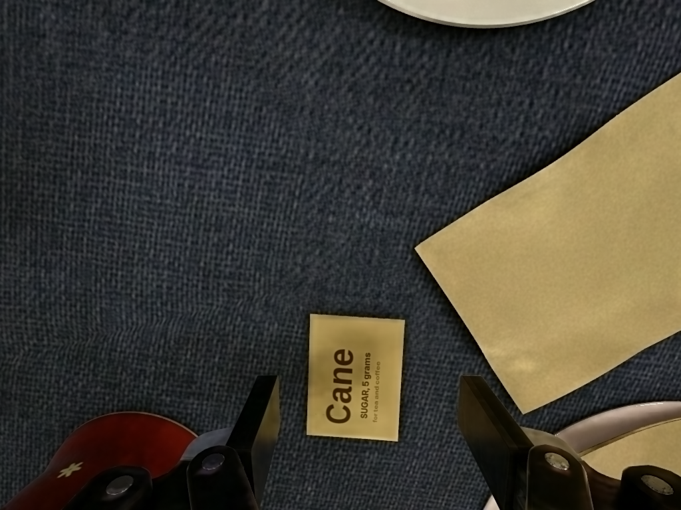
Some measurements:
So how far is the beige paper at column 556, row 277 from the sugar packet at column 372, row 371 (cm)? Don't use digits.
ten centimetres
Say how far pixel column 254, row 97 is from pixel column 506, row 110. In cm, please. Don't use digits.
eleven centimetres
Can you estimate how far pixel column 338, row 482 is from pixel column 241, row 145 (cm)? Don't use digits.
eighteen centimetres
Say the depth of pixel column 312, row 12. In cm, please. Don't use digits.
fourteen centimetres
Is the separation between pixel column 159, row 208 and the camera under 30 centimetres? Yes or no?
yes
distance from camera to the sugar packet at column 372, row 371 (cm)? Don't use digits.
seventeen centimetres
